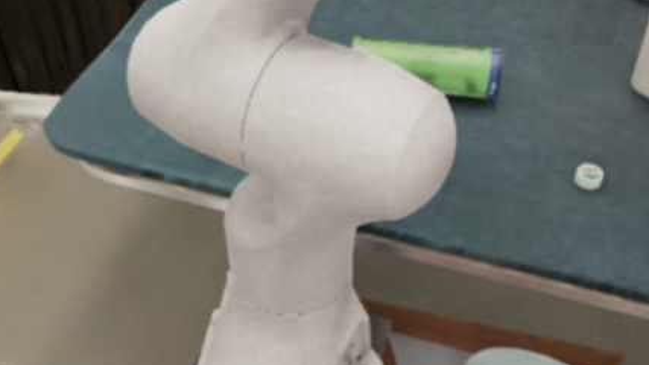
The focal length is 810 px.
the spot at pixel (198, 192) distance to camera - 40.4 in
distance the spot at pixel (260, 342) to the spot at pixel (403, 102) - 11.6 in
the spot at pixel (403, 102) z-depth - 20.5 in
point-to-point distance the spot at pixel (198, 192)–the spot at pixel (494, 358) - 19.0 in
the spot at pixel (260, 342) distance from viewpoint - 28.2 in
